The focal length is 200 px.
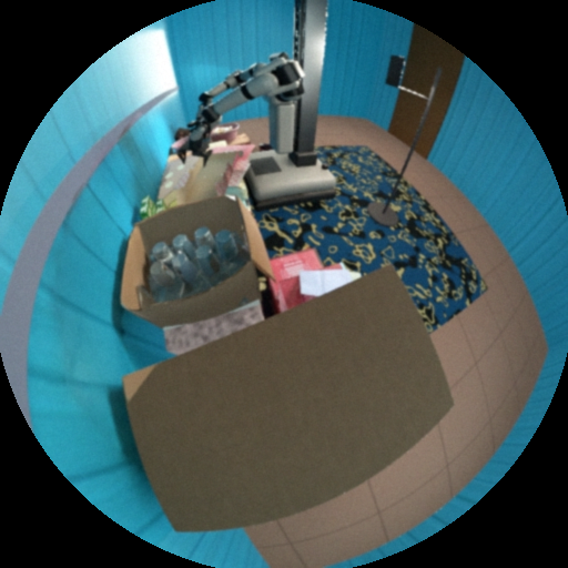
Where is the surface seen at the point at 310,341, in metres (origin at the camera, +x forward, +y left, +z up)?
(0.304, -0.041, -0.089)

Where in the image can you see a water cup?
(165, 276)

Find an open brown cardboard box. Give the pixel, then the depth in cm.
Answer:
(151,232), 52.5 cm

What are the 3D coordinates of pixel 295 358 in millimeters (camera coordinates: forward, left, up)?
(291, -18, -114)

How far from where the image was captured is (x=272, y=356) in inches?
11.51

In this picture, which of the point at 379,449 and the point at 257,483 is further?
the point at 379,449

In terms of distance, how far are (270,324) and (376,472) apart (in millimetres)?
315

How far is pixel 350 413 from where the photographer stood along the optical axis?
24.9cm

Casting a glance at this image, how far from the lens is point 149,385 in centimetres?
25.8

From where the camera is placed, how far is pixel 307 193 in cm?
102.2

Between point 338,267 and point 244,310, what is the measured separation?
314 mm

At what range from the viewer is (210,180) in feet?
2.649

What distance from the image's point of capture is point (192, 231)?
1.937 feet

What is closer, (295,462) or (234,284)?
(295,462)

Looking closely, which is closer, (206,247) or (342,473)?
(342,473)

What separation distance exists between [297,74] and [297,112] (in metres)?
0.473

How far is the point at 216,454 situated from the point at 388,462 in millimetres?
273

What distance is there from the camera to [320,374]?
27.9 cm

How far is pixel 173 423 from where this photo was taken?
23.3 cm

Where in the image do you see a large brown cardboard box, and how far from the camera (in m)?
(341, 361), 0.288 m
